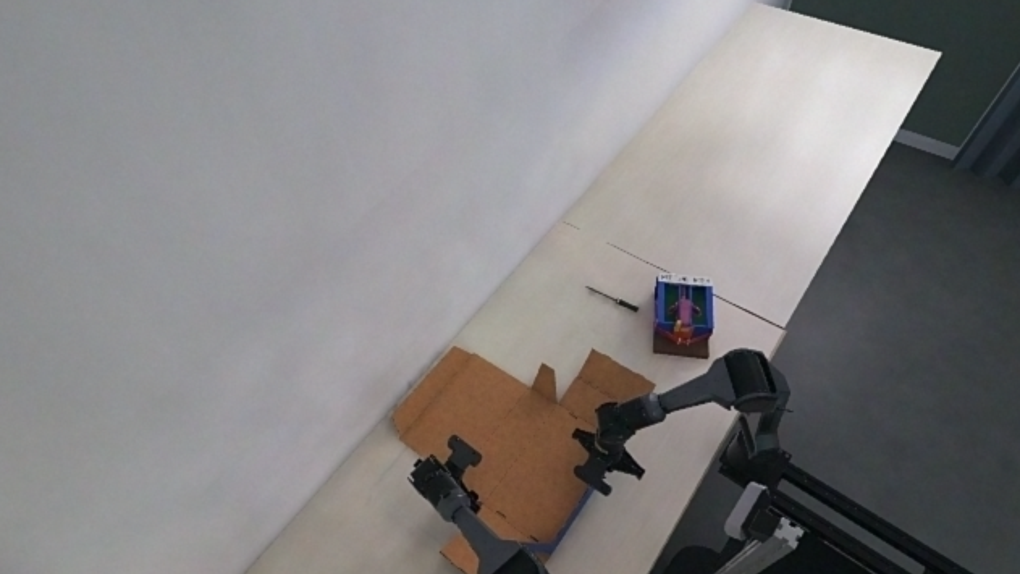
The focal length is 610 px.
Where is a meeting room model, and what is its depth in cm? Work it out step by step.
Pixel: (666, 338)
Opposite edges: (681, 355), (686, 274)
Span in pixels = √((686 - 681)² + (355 - 274)²) = 81 px
Real span ≈ 21.6 cm
Depth = focal length × real span / span in pixels = 610 × 21.6 / 81 = 162.7 cm
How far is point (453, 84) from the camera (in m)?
1.11
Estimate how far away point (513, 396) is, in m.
1.50
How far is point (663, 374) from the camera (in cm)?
151.5
